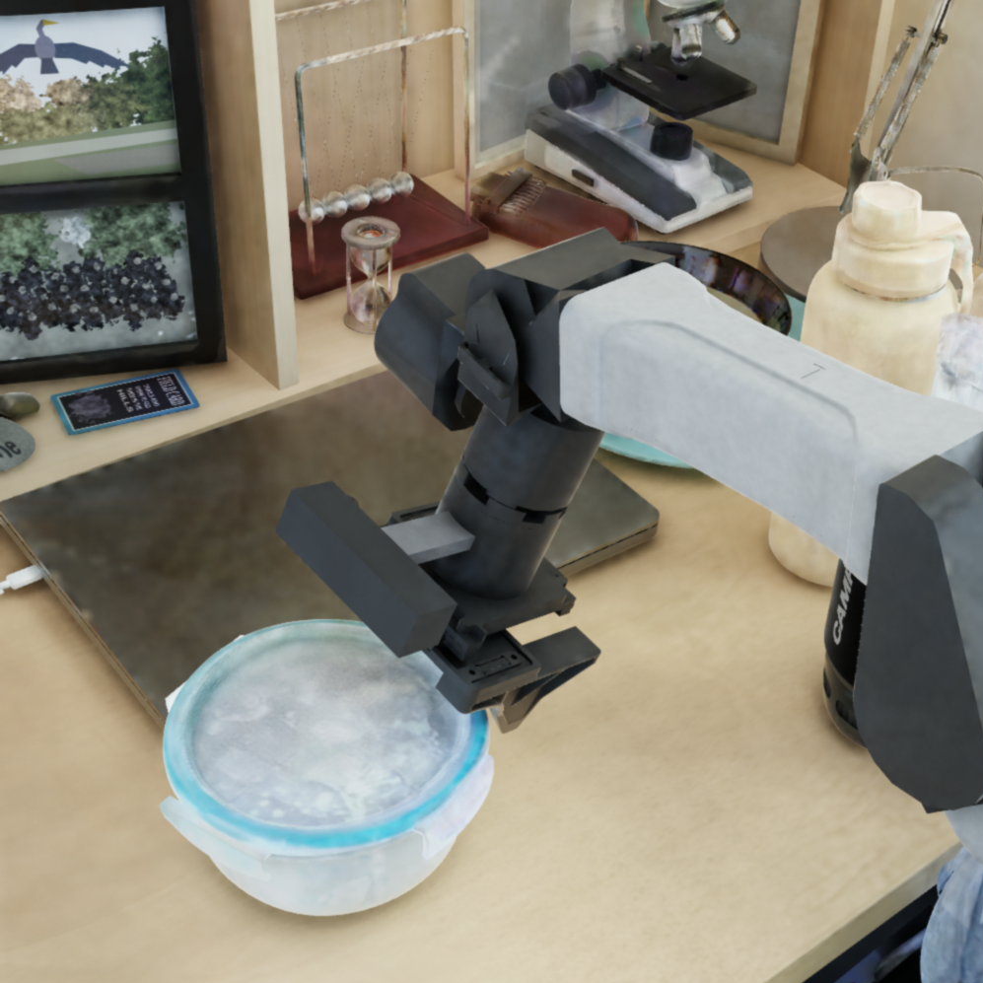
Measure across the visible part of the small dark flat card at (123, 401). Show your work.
Actual span ≈ 9.1 cm
Opposite edges: (59, 415), (189, 387)
Apparent span = sqrt((189 - 59)^2 + (415 - 387)^2) = 133 px
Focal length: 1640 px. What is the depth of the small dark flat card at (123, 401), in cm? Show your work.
Depth = focal length * actual span / apparent span = 1640 * 9.1 / 133 = 112.2 cm
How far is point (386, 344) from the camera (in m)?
0.79
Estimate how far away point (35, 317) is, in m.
1.14
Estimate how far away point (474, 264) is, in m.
0.79
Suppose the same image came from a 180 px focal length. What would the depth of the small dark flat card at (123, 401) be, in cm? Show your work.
Depth = focal length * actual span / apparent span = 180 * 9.1 / 133 = 12.3 cm
